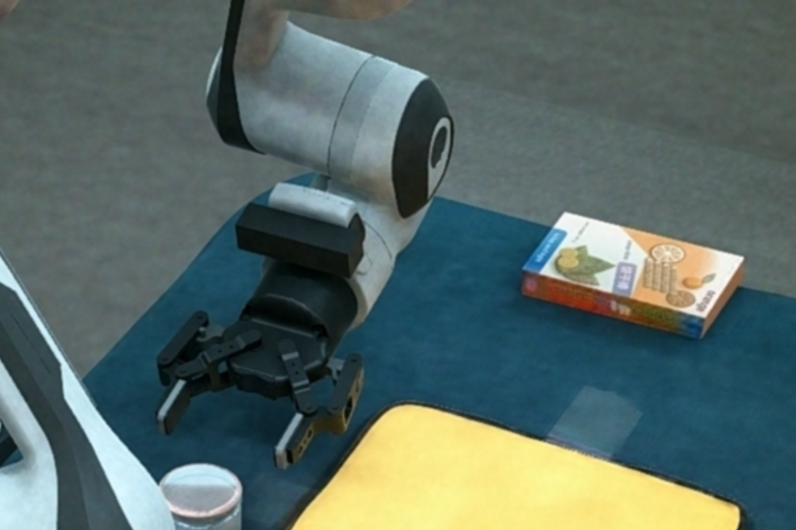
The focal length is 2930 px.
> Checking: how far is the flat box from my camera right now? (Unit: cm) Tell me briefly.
The camera sees the flat box at a depth of 231 centimetres.
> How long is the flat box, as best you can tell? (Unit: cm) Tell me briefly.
The physical length of the flat box comes to roughly 16 centimetres.
